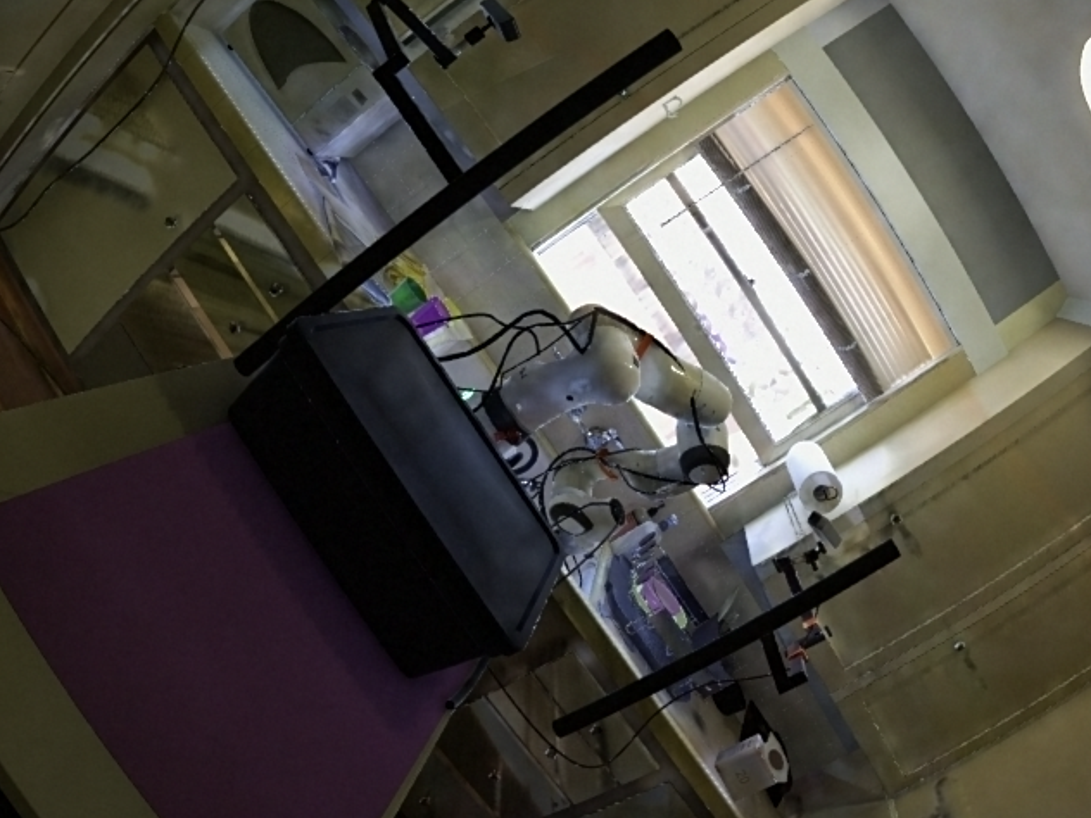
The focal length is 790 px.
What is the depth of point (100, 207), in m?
1.835
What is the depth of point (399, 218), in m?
2.223
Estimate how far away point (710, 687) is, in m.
1.902
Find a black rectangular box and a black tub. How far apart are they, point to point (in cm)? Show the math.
Black rectangular box: pixel (472, 544), depth ≈ 103.8 cm
Black tub: pixel (280, 423), depth ≈ 99.8 cm
Gap across the image ≈ 29.5 cm
Depth gap = 103.8 - 99.8 = 4.0 cm
Distance = √(gap across the image² + depth gap²) = √(29.5² + 4.0²) = 29.8 cm
